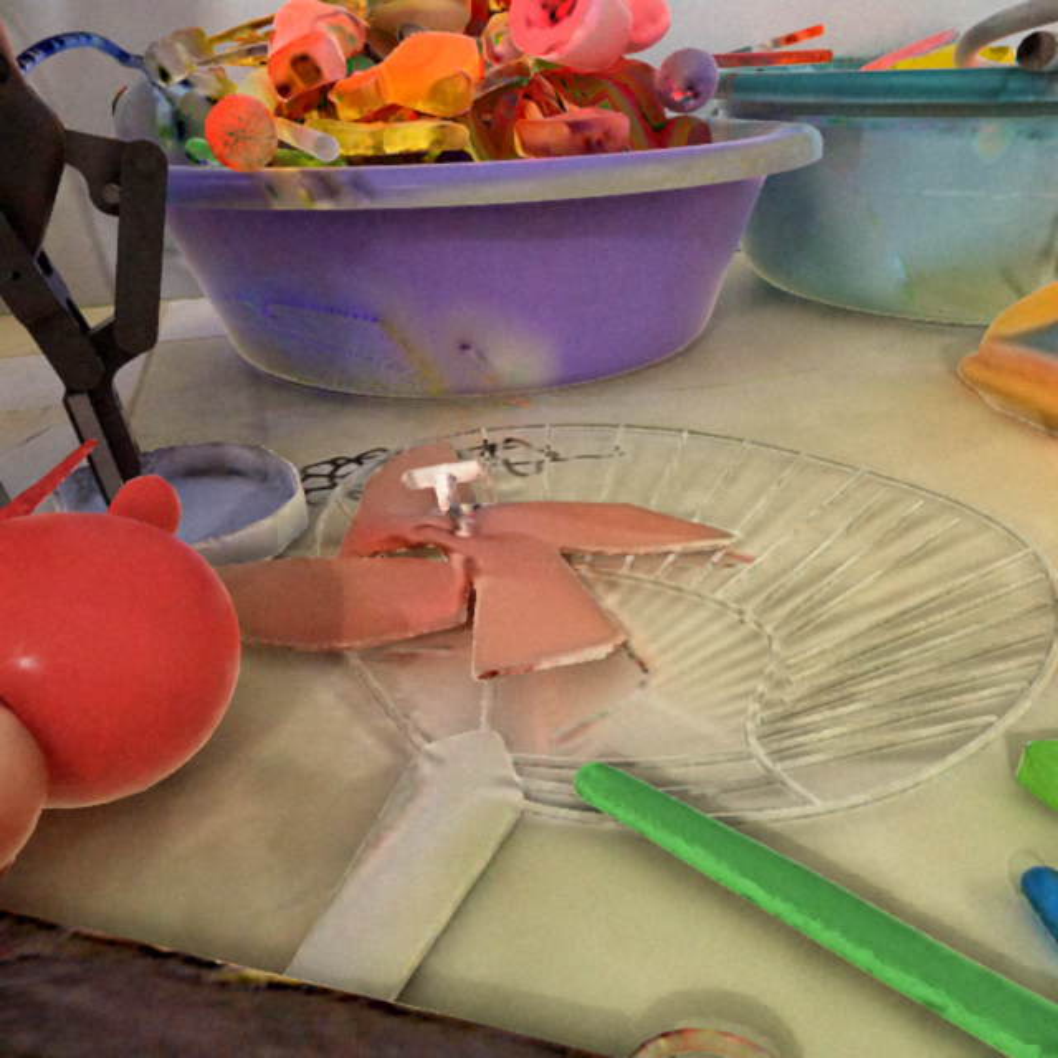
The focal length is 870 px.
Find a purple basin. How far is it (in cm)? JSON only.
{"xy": [536, 235], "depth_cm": 34.1}
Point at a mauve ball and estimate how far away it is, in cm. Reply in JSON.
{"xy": [691, 76], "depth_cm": 35.3}
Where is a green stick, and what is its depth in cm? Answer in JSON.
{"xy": [662, 814], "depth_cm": 16.1}
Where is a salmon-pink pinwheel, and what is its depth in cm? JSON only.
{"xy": [514, 539], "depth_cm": 25.3}
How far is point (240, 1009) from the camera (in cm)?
13.3
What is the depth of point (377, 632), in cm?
22.1
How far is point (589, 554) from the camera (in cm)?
25.9
